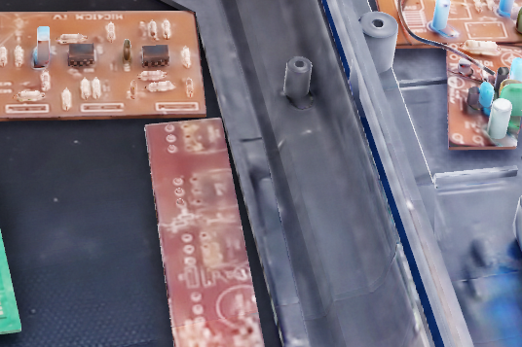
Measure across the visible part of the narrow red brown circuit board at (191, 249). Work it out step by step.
Physical span ~ 2.7 cm
Edge pixels: (161, 254), (245, 242)
Span in pixels = sqrt((245 - 161)**2 + (254 - 242)**2) = 85 px
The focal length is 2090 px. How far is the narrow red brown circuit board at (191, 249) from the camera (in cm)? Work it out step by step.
Depth = focal length * physical span / span in pixels = 2090 * 2.7 / 85 = 66.4 cm
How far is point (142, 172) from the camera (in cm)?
67.8
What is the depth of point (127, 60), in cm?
71.2
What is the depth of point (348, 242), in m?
0.660
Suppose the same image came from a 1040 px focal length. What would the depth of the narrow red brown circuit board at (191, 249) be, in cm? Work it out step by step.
Depth = focal length * physical span / span in pixels = 1040 * 2.7 / 85 = 33.0 cm
